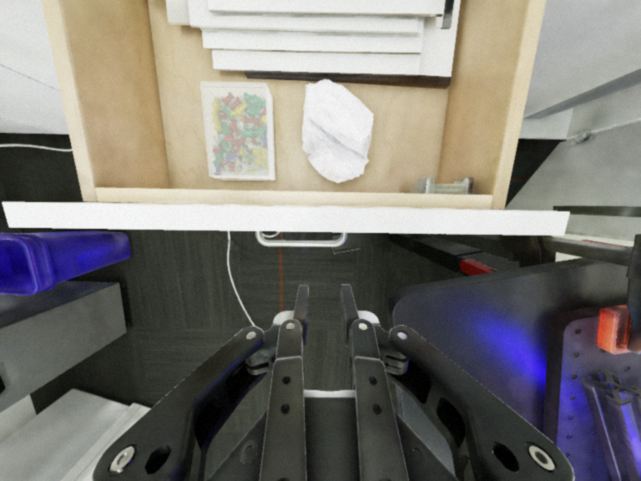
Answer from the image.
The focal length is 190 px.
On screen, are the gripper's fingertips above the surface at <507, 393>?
Yes
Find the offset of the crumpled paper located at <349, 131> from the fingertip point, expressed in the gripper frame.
25 millimetres right; 128 millimetres up; 84 millimetres forward
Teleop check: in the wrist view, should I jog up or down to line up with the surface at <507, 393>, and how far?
135 millimetres down
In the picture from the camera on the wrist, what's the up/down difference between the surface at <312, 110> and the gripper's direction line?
147 millimetres up
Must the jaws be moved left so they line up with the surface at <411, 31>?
No
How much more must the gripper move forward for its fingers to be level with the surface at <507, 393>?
Roughly 12 millimetres
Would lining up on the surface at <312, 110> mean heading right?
No
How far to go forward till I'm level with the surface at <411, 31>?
Roughly 124 millimetres
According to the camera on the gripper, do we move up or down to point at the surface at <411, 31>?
Up
